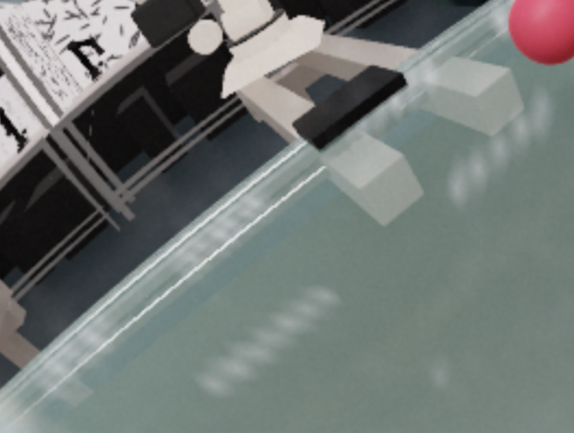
please estimate depth for pixel (572, 25)
Round it.
=> 9 inches
please estimate depth for pixel (531, 22)
Round it.
=> 9 inches
please estimate depth for the pink ball at (533, 29)
Round it.
=> 9 inches
please estimate depth for pixel (365, 86)
Round it.
=> 14 inches
please estimate depth for pixel (326, 114)
Round it.
=> 14 inches
please estimate depth for pixel (324, 125)
Round it.
=> 14 inches
Compute the depth of pixel (402, 84) in camera coordinates. Round it.
=> 14 inches
